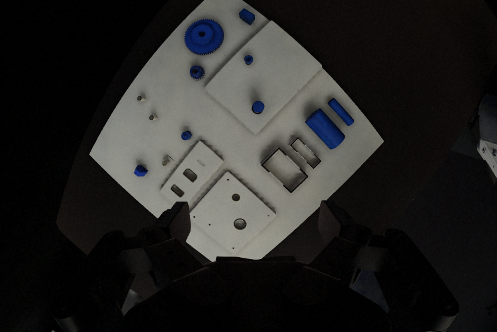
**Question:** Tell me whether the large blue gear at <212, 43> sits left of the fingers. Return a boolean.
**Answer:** True

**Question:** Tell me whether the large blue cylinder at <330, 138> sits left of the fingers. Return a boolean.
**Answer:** False

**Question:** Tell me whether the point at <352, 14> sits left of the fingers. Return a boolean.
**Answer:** False

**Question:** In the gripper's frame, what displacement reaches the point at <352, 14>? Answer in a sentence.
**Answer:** In the end effector's own frame, reaching the point at <352, 14> takes a move of 16.9 centimetres right, 25.3 centimetres up and 23.1 centimetres forward.

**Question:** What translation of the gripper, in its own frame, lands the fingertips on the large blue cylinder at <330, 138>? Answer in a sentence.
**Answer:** In the end effector's own frame, reaching the large blue cylinder at <330, 138> takes a move of 11.3 centimetres right, 3.0 centimetres up and 18.9 centimetres forward.

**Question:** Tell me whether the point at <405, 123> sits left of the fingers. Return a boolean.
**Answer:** False

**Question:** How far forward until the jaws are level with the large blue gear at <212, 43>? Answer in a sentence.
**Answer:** To be level with the large blue gear at <212, 43>, the gripper must still advance 21.5 centimetres.

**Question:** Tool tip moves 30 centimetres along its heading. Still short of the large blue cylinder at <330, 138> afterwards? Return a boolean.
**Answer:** False

